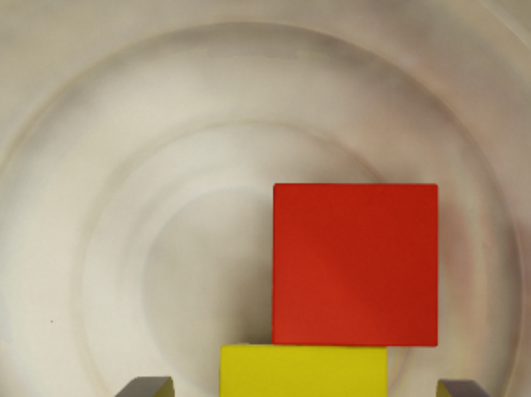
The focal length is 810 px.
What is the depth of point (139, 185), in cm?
17.6
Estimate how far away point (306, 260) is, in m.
0.145
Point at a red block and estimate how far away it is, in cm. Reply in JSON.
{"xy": [329, 257], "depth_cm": 14.5}
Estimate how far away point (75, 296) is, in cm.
17.4
